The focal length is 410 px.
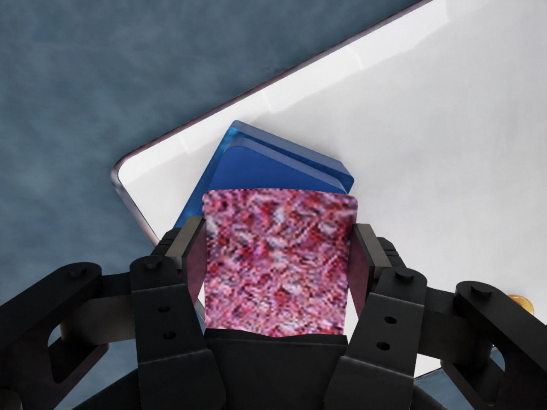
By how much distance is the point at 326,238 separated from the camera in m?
0.15

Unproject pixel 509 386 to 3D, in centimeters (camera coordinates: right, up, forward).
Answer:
(5.1, -3.9, 8.9)

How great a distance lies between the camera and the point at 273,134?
0.755 feet

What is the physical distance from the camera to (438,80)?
0.736ft

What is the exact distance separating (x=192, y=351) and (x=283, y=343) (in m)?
0.02

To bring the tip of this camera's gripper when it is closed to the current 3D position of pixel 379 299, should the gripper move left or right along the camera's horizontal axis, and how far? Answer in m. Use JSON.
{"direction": "right", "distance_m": 0.022}

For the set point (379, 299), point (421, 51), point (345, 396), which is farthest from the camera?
point (421, 51)

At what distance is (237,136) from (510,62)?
0.505 ft

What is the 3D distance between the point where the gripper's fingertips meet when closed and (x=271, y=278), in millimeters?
16

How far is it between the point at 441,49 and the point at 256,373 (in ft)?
0.67

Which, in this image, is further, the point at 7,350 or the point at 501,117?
the point at 501,117

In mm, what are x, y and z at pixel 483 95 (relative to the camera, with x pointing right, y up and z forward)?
(116, 61, 227)

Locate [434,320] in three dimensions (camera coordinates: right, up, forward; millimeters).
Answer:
(42, -30, 107)

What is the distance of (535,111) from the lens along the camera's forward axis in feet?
0.76

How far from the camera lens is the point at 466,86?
22.6 centimetres

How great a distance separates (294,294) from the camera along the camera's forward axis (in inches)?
6.50

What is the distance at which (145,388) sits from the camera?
2.41 inches

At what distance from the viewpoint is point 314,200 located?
15.1cm

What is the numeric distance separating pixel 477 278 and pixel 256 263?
174mm

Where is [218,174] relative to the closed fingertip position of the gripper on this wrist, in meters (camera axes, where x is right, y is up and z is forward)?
(-0.026, 0.029, 0.025)

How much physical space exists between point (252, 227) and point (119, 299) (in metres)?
0.06

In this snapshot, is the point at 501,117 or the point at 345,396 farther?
the point at 501,117

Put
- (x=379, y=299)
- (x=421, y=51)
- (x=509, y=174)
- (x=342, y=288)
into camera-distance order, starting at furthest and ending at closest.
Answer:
(x=509, y=174) → (x=421, y=51) → (x=342, y=288) → (x=379, y=299)

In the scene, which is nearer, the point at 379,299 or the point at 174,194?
the point at 379,299

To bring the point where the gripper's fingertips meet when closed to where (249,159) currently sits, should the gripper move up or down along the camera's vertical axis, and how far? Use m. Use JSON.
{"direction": "up", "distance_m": 0.035}

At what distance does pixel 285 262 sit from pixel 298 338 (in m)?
0.07

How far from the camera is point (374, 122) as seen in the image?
231 mm
